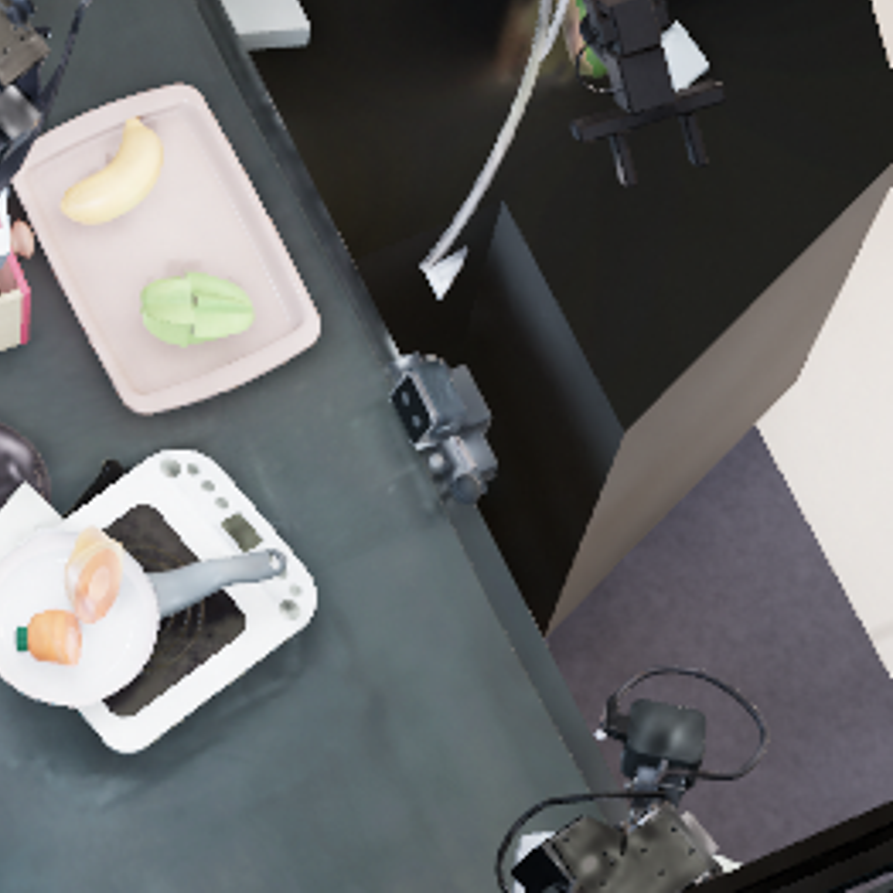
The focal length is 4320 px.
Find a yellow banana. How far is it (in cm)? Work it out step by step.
Pixel: (110, 182)
Opposite edges: (81, 222), (156, 135)
Size in pixels = √((156 − 81)² + (222 − 135)²) = 115 px
Real size ≈ 8.1 cm
Depth = focal length × real size / size in pixels = 4320 × 8.1 / 115 = 304.3 cm
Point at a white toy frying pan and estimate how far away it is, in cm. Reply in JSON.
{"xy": [1, 611], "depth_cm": 284.7}
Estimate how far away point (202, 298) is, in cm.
292.3
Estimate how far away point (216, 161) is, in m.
3.012
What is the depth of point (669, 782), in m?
2.631
